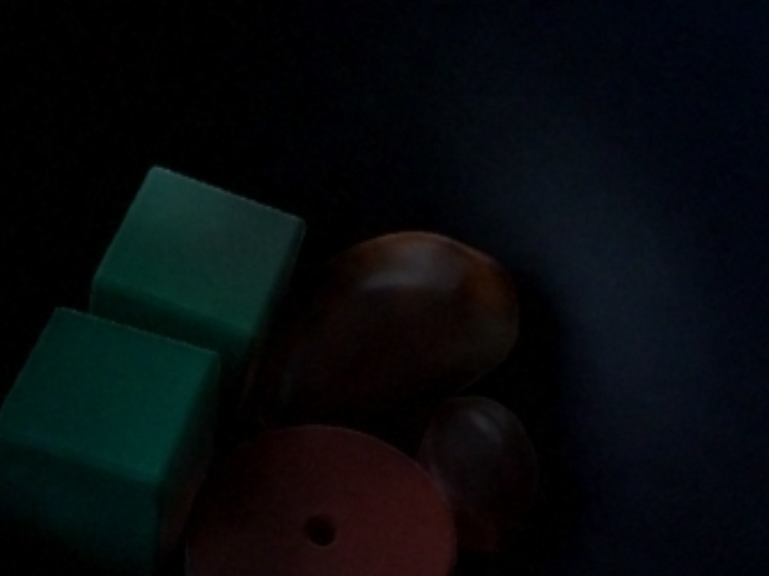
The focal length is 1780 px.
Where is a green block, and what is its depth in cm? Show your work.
Pixel: (63, 427)
Edge pixels: (65, 557), (137, 329)
Apparent size = √((137 - 65)² + (557 - 329)²) = 239 px
Physical size ≈ 3.4 cm
Distance = focal length × physical size / apparent size = 1780 × 3.4 / 239 = 25.3 cm
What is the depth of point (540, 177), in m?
0.286
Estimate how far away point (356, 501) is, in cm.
25.1
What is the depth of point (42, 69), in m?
0.285
